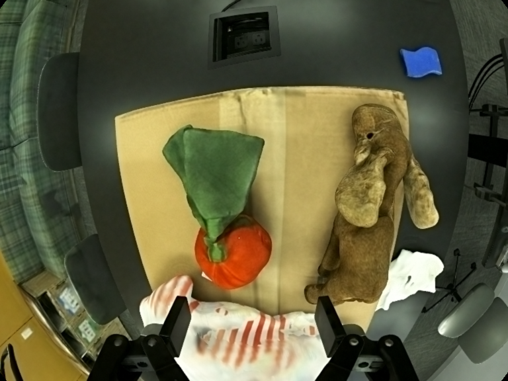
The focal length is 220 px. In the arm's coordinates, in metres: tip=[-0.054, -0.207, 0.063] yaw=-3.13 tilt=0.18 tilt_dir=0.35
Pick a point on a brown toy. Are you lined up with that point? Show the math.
Brown toy: pixel (351, 244)
Going straight down, the gripper lands at: (263, 254)
Offset right in the image ≈ 0.075 m
Offset up in the image ≈ 0.024 m
Image right, in the arm's axes = (cos(yaw), sin(yaw)) = (cos(-3.13), sin(-3.13)) = (-1.000, -0.012)
Image up, in the arm's axes = (-sin(yaw), cos(yaw)) = (0.012, -1.000)
Move = offset right × image right + offset up × image up = 0.075 × (-1.000, -0.012) + 0.024 × (0.012, -1.000) = (-0.075, -0.025) m
Target = tip + move = (-0.054, -0.207) + (-0.075, -0.025) = (-0.129, -0.232) m
Distance to move = √((-0.075)² + (-0.025)²) = 0.079 m
Lined up (within 0.02 m)? 0.079 ≥ 0.02, so no
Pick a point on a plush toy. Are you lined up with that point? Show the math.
Plush toy: pixel (229, 161)
Going straight down, the gripper lands at: (263, 254)
Offset right in the image ≈ -0.028 m
Offset up in the image ≈ 0.087 m
Image right, in the arm's axes = (cos(yaw), sin(yaw)) = (cos(-3.13), sin(-3.13)) = (-1.000, -0.012)
Image up, in the arm's axes = (-sin(yaw), cos(yaw)) = (0.012, -1.000)
Move = offset right × image right + offset up × image up = -0.028 × (-1.000, -0.012) + 0.087 × (0.012, -1.000) = (0.029, -0.087) m
Target = tip + move = (-0.054, -0.207) + (0.029, -0.087) = (-0.025, -0.294) m
Distance to move = √(0.029² + (-0.087)²) = 0.092 m
Lined up (within 0.02 m)? 0.092 ≥ 0.02, so no
